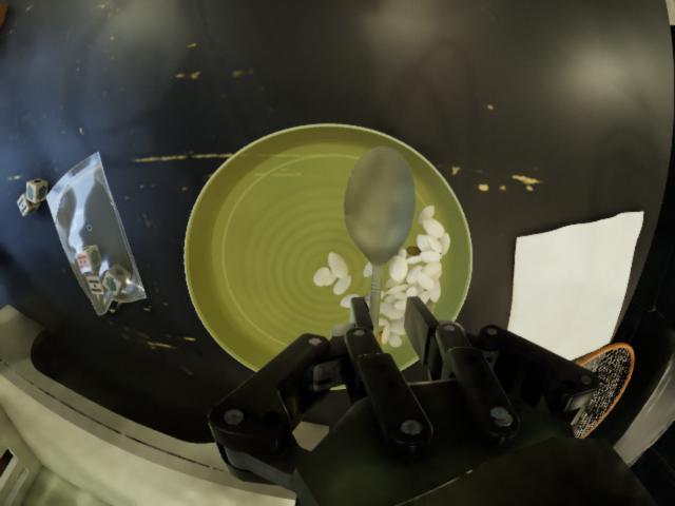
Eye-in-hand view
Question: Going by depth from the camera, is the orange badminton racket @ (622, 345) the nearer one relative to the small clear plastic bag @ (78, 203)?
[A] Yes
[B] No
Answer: [B] No

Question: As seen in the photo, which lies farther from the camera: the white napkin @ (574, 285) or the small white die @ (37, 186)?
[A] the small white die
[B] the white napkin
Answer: [B] the white napkin

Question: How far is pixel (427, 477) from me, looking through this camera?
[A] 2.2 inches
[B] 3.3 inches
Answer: [A] 2.2 inches

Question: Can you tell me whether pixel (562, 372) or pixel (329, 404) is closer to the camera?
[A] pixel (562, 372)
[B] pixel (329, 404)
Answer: [A] pixel (562, 372)

